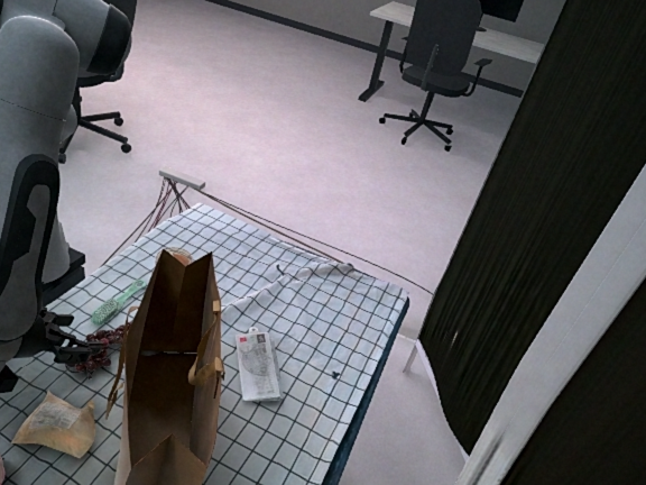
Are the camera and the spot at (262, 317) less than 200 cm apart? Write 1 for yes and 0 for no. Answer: 1
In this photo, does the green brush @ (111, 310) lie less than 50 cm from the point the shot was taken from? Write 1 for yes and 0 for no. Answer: 0
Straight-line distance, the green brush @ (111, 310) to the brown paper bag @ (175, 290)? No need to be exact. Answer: 26 cm.
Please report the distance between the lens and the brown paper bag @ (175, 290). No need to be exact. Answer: 93 cm.
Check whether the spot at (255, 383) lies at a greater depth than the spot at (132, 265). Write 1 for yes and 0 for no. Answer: 0
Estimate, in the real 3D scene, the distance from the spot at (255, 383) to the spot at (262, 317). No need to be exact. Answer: 20 cm.
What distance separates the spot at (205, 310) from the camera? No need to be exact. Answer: 96 cm.
